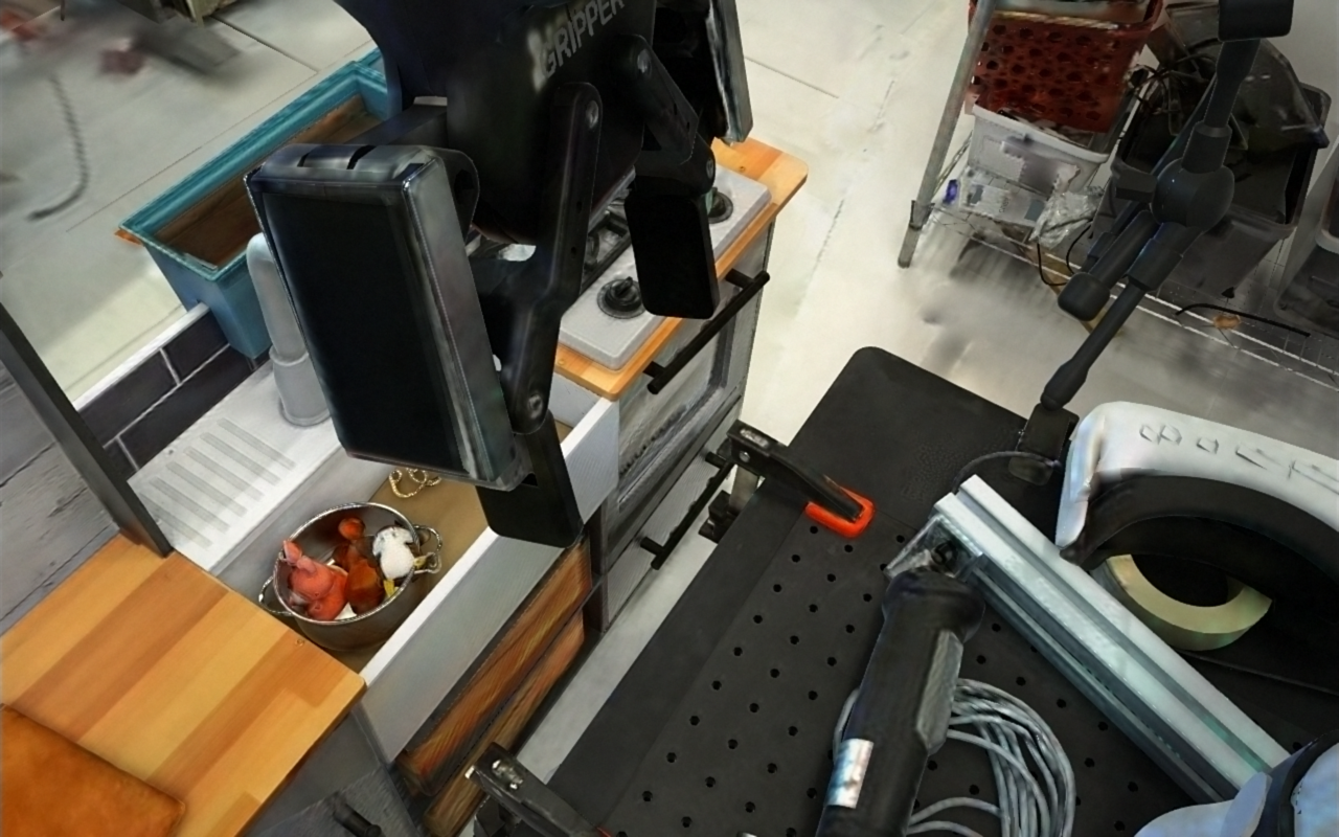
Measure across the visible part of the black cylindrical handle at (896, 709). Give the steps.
Physical size ~ 5.0 cm
Opposite edges: (855, 698), (948, 725)
Apparent size = sqrt((948 - 855)**2 + (725 - 698)**2) = 97 px
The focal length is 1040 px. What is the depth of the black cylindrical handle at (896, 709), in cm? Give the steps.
Depth = focal length * physical size / apparent size = 1040 * 5.0 / 97 = 53.6 cm
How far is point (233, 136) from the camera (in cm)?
200.8
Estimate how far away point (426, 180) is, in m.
0.16
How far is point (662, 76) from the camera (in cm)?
22.9
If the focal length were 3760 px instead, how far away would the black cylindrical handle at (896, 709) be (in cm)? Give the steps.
Depth = focal length * physical size / apparent size = 3760 * 5.0 / 97 = 193.8 cm
